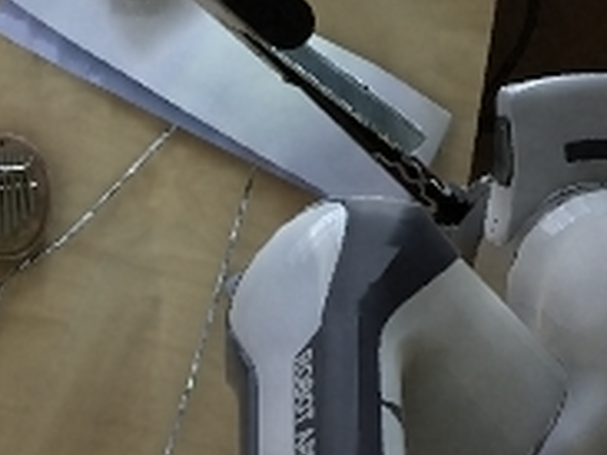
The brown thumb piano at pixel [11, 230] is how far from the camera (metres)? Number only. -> 1.4
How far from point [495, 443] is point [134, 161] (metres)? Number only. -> 0.5
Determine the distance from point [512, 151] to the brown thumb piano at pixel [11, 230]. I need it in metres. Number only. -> 0.4
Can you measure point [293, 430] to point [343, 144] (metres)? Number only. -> 0.6
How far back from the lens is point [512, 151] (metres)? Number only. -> 1.0
